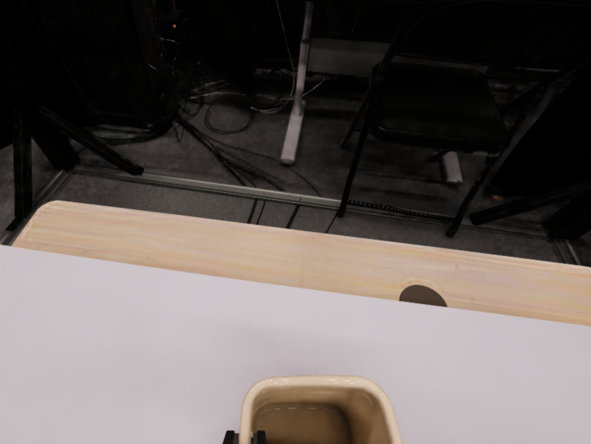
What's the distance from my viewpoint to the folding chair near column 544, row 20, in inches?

approximately 27.1 in

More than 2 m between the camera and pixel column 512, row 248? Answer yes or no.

no

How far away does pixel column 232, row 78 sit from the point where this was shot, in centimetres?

approximately 175.2 cm

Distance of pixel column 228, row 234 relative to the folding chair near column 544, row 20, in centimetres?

approximately 77.8 cm

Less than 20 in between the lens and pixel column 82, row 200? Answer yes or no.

no

